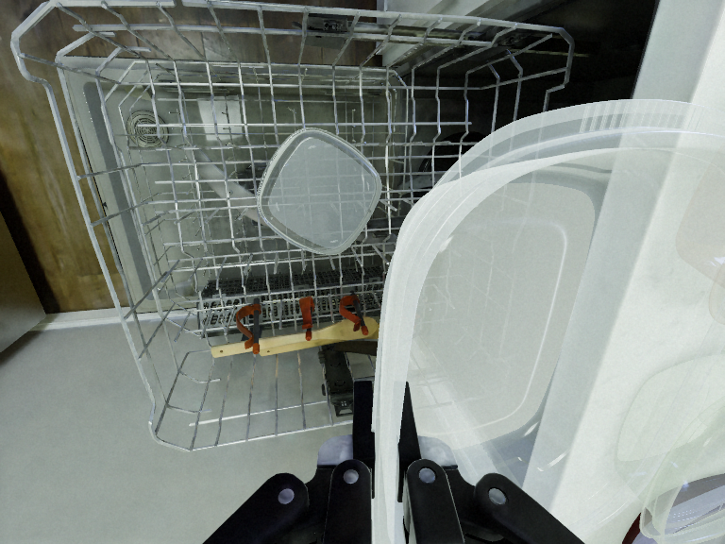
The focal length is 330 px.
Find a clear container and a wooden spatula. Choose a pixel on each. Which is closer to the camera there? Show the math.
Clear container: pixel (321, 219), depth ≈ 45.1 cm
Wooden spatula: pixel (275, 349), depth ≈ 62.8 cm
Compare the depths: 45.1 < 62.8
Closer: clear container
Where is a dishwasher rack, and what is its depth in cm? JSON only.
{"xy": [332, 29], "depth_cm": 35.1}
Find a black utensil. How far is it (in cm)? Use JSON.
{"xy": [343, 346], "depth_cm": 63.7}
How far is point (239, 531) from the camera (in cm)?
8.4
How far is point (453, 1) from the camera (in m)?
0.499
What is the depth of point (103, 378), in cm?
76.8
